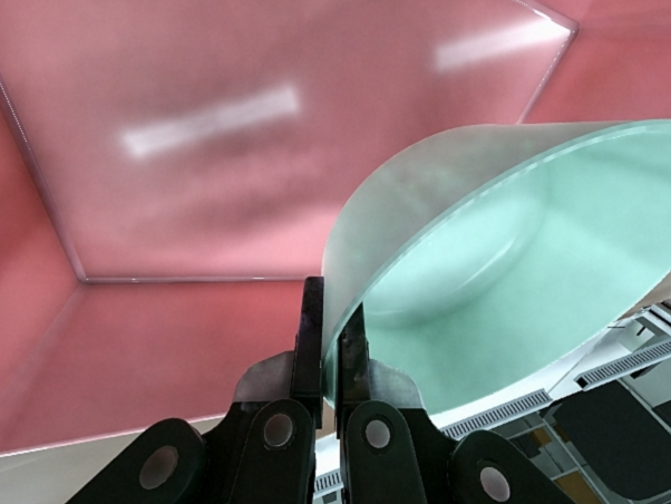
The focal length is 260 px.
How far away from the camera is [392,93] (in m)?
0.158

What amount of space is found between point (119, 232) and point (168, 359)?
0.287ft

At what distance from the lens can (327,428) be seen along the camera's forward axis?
0.490 metres

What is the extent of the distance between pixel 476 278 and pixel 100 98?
0.209m

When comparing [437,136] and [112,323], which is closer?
[437,136]

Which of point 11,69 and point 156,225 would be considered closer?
point 11,69

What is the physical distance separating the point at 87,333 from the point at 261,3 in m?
0.208

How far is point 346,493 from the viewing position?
0.196ft

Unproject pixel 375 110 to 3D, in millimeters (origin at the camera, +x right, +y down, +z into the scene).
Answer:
(25, -89, 162)

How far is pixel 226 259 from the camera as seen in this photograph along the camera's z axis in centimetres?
20.4

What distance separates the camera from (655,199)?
76 millimetres

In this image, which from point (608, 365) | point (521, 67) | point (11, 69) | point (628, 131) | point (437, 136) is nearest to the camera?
point (628, 131)

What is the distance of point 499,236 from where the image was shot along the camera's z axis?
0.126 meters

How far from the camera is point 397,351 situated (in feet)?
0.419

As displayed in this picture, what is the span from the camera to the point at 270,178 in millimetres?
173

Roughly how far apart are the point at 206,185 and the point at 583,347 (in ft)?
3.093

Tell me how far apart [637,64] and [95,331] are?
34.9cm

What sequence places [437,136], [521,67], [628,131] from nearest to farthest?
[628,131] → [437,136] → [521,67]

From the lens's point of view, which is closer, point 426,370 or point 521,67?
point 426,370

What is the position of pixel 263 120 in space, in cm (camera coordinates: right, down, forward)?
(-4.2, -7.6, 15.0)

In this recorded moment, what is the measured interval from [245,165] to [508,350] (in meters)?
0.175

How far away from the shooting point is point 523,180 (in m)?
0.105

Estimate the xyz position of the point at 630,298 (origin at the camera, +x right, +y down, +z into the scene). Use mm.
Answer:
(108, 17, 97)
